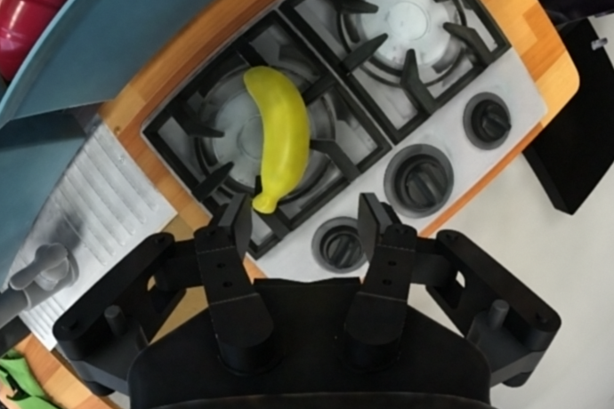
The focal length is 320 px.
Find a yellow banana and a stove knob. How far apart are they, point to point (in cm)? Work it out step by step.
Yellow banana: at (286, 132), depth: about 17.9 cm
Stove knob: at (342, 243), depth: about 23.5 cm
Difference in the image plane: about 8.1 cm
Depth difference = 23.5 - 17.9 = 5.6 cm
Straight-line distance = sqrt(difference in the image plane^2 + depth difference^2) = sqrt(8.1^2 + 5.6^2) = 9.8 cm
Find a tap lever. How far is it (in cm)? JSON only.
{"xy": [54, 253], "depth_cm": 20.3}
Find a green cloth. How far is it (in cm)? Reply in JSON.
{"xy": [11, 377], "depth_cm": 28.1}
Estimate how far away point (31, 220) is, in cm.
19.5
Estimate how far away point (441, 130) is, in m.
0.235
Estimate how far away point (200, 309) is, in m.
0.368
